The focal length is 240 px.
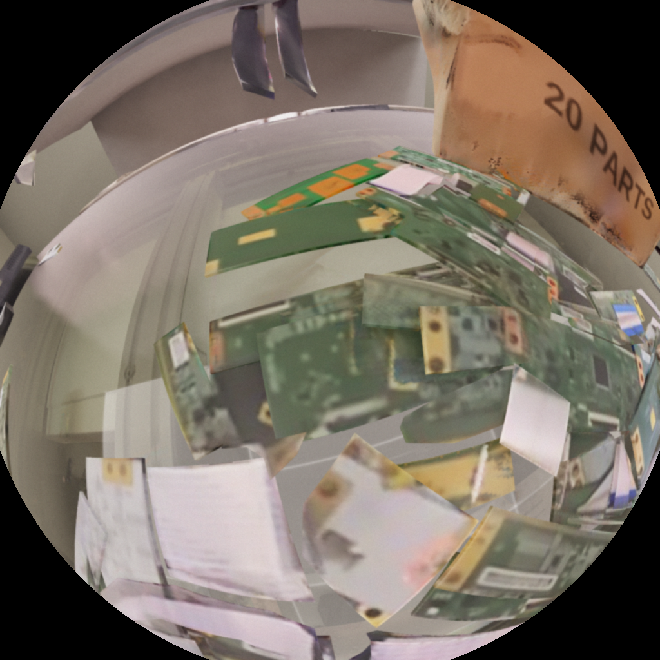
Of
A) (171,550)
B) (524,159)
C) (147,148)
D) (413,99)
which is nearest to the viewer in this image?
(171,550)

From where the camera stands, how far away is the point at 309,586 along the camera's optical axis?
0.044 metres

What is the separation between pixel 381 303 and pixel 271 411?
0.052 meters

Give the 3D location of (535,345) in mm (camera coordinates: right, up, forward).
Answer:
(79, -6, 70)

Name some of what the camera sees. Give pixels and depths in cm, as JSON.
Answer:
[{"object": "dark green board", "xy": [306, 232], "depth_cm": 11.7}, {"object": "white flat sheet", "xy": [221, 511], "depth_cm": 5.8}]

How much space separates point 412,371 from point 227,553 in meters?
0.089

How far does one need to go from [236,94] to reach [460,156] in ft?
2.680

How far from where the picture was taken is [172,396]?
7.9cm

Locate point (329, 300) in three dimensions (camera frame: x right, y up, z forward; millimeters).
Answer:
(0, 12, 95)

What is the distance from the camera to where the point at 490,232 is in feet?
0.375

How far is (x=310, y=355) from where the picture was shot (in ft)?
0.267

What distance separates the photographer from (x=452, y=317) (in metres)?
0.076

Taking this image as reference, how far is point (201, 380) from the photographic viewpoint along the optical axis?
8.2cm

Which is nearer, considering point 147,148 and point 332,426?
point 332,426

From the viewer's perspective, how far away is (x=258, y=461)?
6.7 centimetres

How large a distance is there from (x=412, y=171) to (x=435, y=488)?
0.203 m

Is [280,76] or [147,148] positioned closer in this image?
[280,76]

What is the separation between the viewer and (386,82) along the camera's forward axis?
0.535 metres
